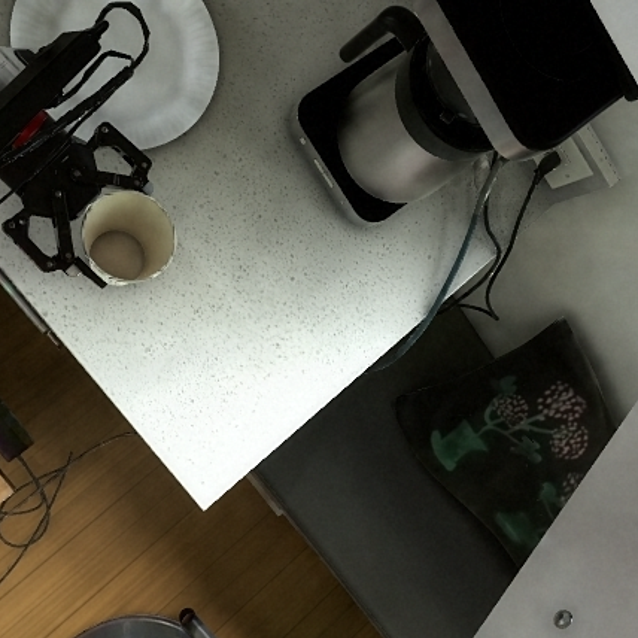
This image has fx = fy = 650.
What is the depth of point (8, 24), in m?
0.707
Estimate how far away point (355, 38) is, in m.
0.681
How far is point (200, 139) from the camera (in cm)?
76.7
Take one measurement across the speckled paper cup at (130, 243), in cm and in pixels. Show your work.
Real size ≈ 9.5 cm
Opposite edges: (113, 191), (143, 281)
Size in the image = √((143 − 113)² + (281 − 191)²) = 95 px
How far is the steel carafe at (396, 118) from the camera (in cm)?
69.1
